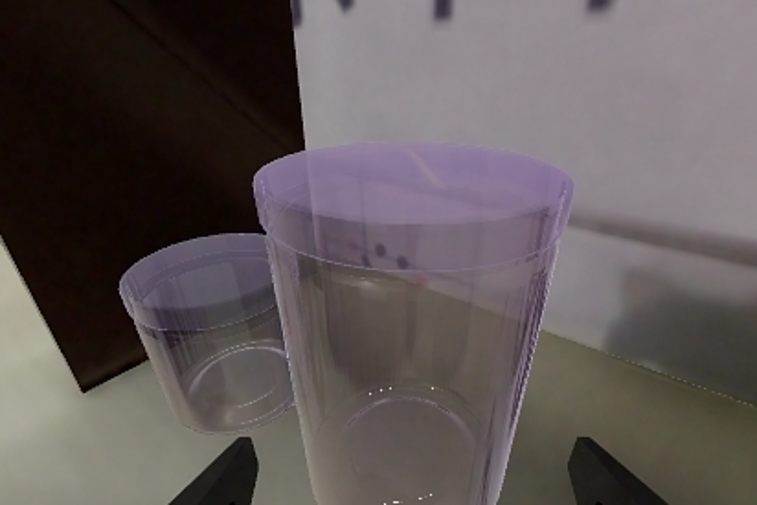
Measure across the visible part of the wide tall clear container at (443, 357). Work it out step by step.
Actual span ≈ 7.8 cm
Edge pixels: (290, 368), (541, 319)
Span in the image = √((541 - 290)² + (368 - 319)²) = 256 px
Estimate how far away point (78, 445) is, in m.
0.192
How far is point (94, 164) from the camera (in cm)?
19.5
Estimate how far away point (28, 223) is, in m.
0.181
